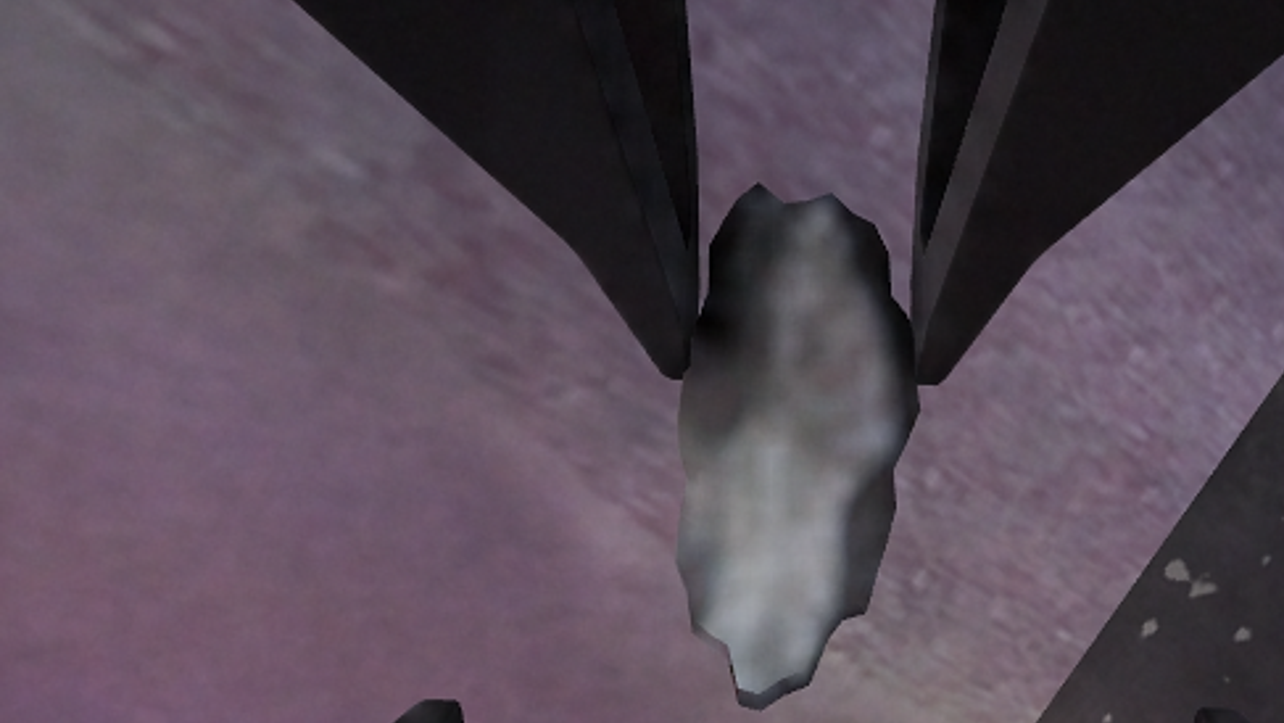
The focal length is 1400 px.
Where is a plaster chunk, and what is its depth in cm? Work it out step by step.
Pixel: (755, 550)
Endpoints: (738, 703), (840, 200)
Size in pixels = √((840 - 738)² + (703 - 200)²) = 513 px
Actual size ≈ 5.7 cm
Depth = focal length × actual size / size in pixels = 1400 × 5.7 / 513 = 15.6 cm
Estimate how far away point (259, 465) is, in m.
0.258
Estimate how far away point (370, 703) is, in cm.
29.1
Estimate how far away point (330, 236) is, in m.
0.248
